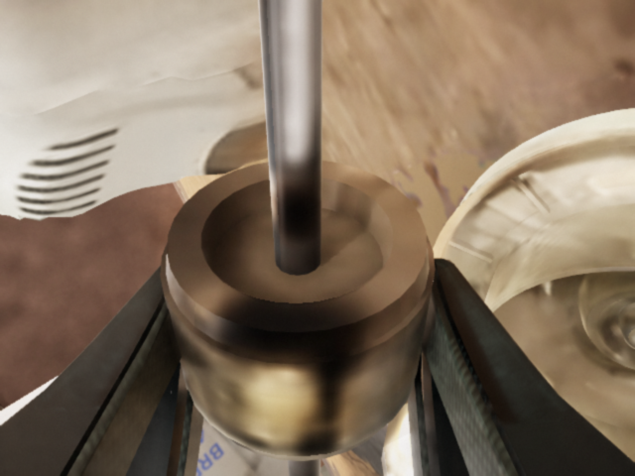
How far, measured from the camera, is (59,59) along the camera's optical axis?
0.24m

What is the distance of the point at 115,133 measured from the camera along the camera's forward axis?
266 millimetres

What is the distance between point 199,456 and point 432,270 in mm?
358

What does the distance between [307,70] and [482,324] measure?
0.04 m

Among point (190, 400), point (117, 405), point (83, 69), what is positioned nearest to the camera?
point (117, 405)

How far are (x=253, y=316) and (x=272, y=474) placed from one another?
393 mm

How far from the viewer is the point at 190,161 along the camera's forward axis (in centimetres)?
30.4

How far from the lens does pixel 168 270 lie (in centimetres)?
8.1

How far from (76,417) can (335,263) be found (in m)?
0.04

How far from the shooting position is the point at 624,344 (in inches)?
6.74

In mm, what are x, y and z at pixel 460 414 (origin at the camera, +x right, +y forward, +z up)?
(16, 70, -20)

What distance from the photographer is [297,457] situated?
0.293 feet

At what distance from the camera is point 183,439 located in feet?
0.30

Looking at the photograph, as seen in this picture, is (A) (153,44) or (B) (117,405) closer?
(B) (117,405)

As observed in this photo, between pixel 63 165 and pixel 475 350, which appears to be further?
pixel 63 165

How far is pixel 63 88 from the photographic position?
0.795 ft

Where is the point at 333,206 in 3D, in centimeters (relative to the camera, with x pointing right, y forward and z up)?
(0.3, 9.5, 0.5)
